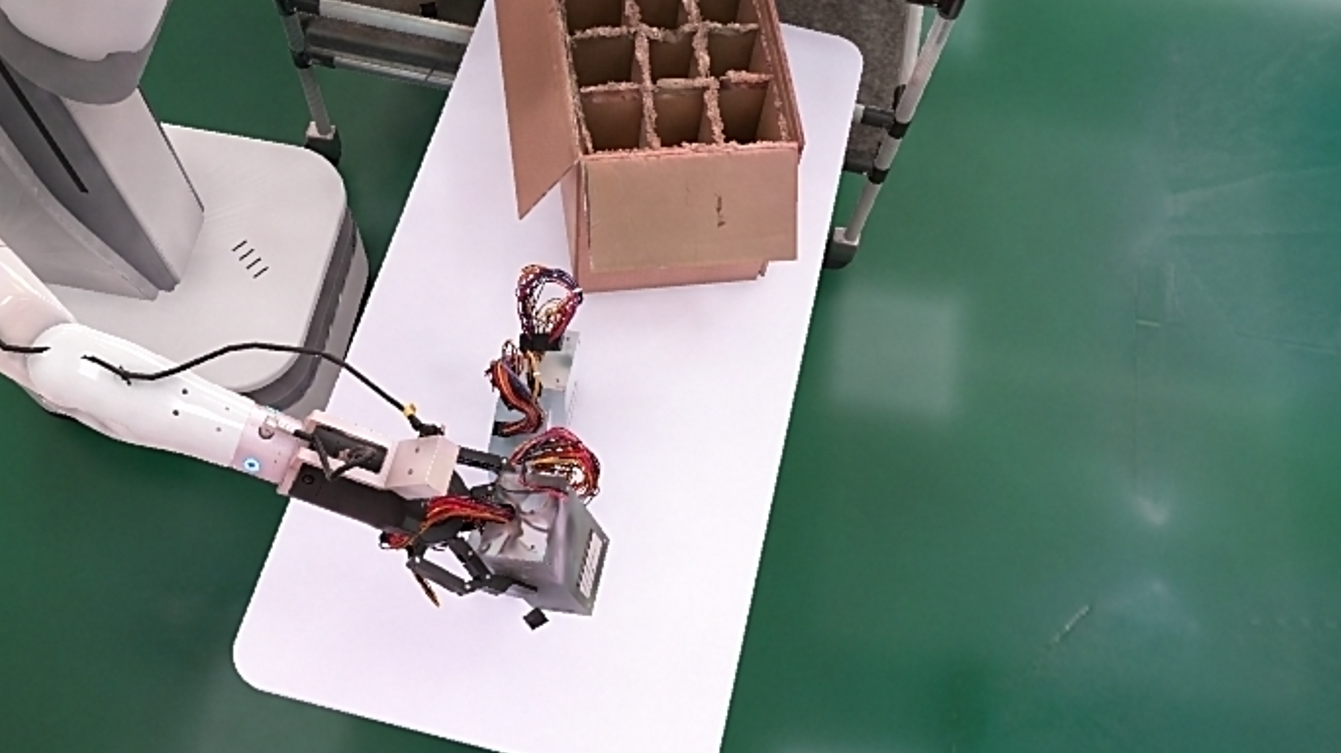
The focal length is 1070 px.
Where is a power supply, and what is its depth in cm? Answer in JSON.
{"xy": [516, 404], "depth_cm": 112.8}
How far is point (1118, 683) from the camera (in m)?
1.912
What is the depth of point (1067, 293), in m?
2.206
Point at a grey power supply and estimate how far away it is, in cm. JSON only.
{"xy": [547, 524], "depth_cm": 94.6}
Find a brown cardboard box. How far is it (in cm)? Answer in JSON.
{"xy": [598, 53], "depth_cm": 134.9}
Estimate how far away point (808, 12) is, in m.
1.965
